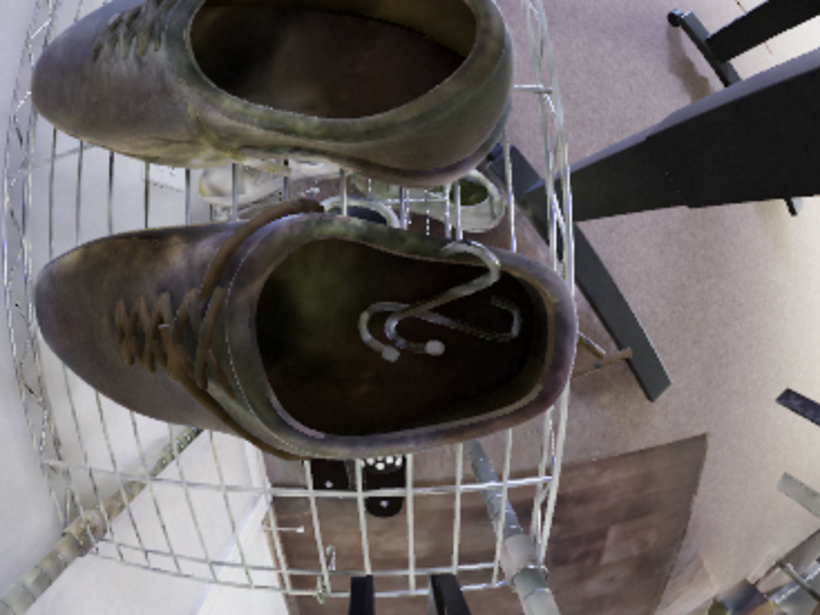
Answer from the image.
Q: What distance is the brown shoe at (304, 379) from the robot's fingertips? Roughly is fine.
A: 0.11 m
Q: Which is nearer the gripper: the metal hook at (392, 334), or the shoe rack at (519, 560)?
A: the metal hook
Q: How far is point (191, 269) from my fingertips? Roughly is fine.
A: 0.13 m
Q: My fingers vs the shoe at (284, 7): how far apart, left to right? Roughly is fine.
A: 0.06 m to the left
Q: Tell me whether the hand should shift up or down, as the wrist camera sees it, to point at the shoe at (284, 7).
A: up
Q: Q: lateral offset of point (70, 593) from the end effector's fingertips. Roughly is fine.
A: 0.31 m to the left
Q: in gripper frame, up/down to point (70, 593)? Roughly is fine.
A: 0.16 m down
